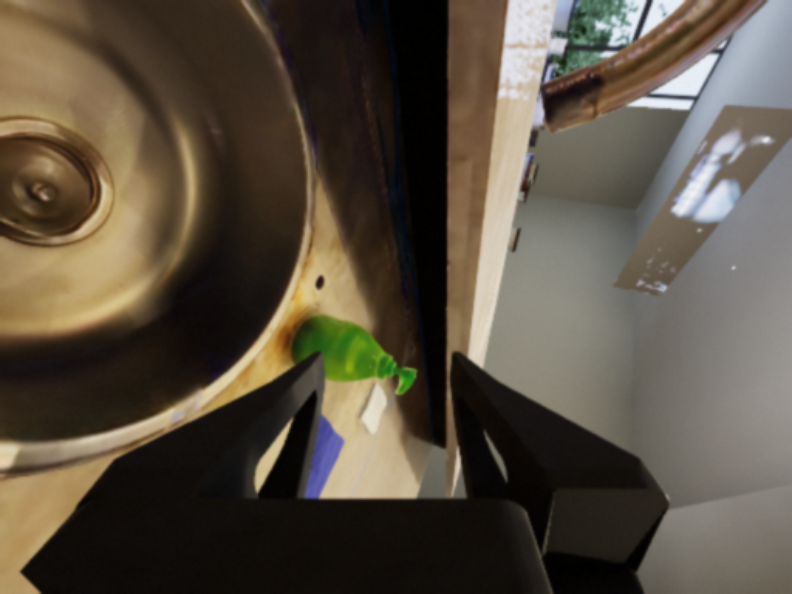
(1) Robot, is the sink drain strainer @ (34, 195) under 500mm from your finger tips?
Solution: yep
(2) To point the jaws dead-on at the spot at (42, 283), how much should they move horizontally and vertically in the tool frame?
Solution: 332mm left, 59mm down
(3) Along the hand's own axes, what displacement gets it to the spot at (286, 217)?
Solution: 134mm left, 31mm down, 331mm forward
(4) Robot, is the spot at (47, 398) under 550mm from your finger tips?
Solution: yep
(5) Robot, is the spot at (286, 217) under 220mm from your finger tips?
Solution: nope
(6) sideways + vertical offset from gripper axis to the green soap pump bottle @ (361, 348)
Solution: 43mm left, 189mm down
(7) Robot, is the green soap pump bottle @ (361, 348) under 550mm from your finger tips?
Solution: yep
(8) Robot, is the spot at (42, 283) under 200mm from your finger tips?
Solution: nope
